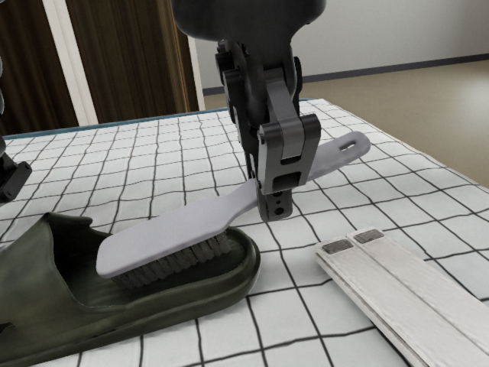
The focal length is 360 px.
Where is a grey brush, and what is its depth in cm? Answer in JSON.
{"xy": [146, 248], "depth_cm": 25.1}
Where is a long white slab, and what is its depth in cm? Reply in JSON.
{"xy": [388, 294], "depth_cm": 23.4}
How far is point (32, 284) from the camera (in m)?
0.222
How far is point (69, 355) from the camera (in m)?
0.230
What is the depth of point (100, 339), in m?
0.231
